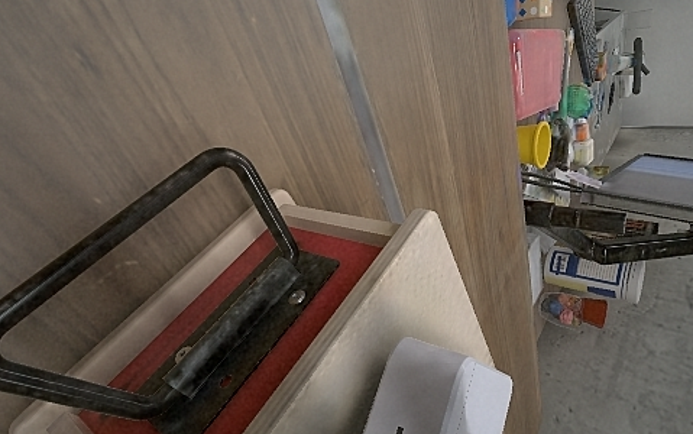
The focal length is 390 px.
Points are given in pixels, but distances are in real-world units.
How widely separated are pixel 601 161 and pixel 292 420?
6.358 ft

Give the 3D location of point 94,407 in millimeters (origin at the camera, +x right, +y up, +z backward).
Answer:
(-75, -61, -141)

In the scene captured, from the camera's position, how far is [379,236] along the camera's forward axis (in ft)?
0.579

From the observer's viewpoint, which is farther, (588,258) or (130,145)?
(588,258)

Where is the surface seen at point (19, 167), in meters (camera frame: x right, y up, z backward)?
(-0.112, 0.017, -0.170)

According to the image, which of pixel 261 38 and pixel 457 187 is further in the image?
pixel 457 187

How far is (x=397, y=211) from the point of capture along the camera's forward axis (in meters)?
0.324

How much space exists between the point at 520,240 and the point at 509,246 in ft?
0.129

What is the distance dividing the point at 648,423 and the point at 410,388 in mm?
954

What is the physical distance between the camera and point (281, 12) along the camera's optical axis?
0.231 meters

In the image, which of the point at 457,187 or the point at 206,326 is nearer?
the point at 206,326

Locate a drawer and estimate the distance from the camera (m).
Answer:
[194, 418], 0.148 m

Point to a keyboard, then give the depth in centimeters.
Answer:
[583,29], 83.0 centimeters

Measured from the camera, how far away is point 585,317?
0.912m

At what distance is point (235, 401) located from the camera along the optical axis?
147 millimetres

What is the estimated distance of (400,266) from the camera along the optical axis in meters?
0.150

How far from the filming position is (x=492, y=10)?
15.48 inches

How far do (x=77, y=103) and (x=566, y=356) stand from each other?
42.76 inches

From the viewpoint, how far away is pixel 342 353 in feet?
0.437
